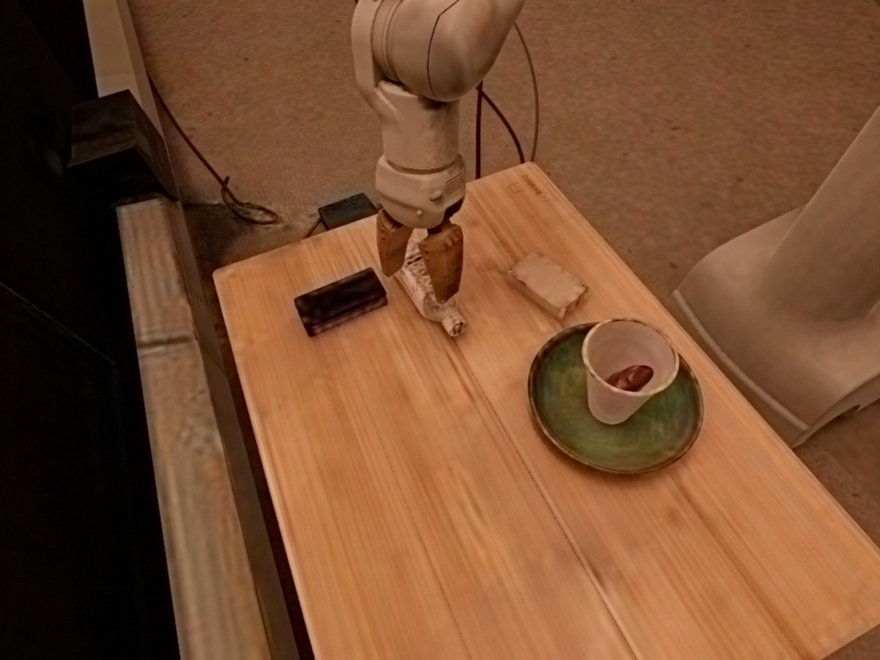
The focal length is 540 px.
proximity winner the dark rectangular block seen at 372,296 vs the translucent plastic cup	The translucent plastic cup
length estimate for the dark rectangular block seen at 372,296	12.8 centimetres
grip width for the dark rectangular block seen at 372,296	6.4 centimetres
